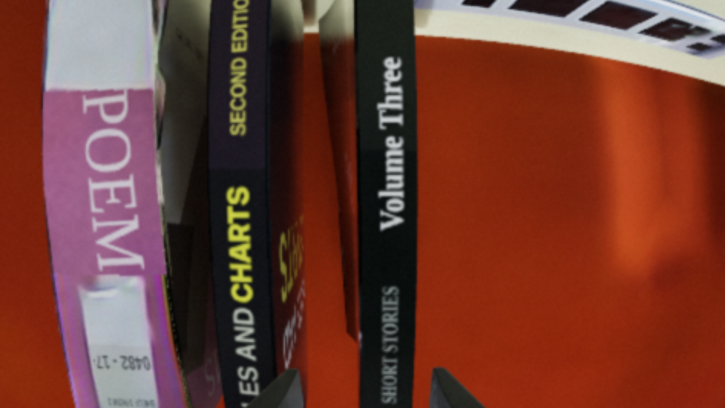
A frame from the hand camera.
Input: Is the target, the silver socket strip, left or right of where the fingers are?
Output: right
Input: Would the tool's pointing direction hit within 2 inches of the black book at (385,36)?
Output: no
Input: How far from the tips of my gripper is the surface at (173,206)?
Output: 3.5 inches
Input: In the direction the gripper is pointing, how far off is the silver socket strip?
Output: 5.4 inches
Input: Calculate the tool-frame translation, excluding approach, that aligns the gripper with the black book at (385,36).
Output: right: 0.2 inches and up: 3.3 inches
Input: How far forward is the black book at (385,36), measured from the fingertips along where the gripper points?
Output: 1.7 inches
